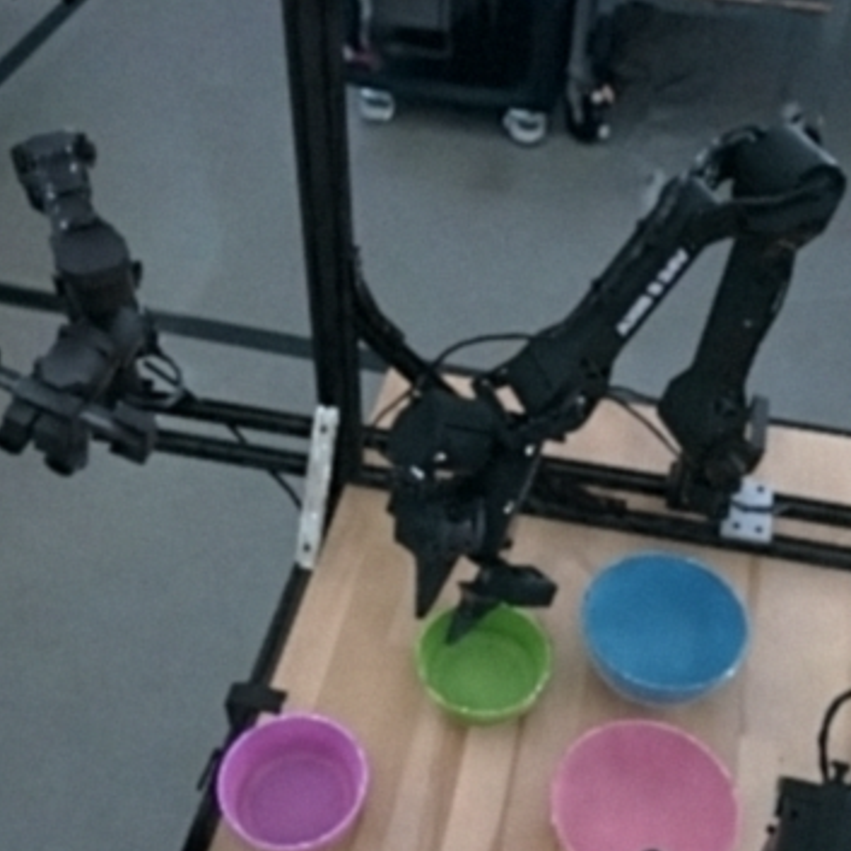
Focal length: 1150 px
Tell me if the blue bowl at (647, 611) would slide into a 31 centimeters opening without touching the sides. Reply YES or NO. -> YES
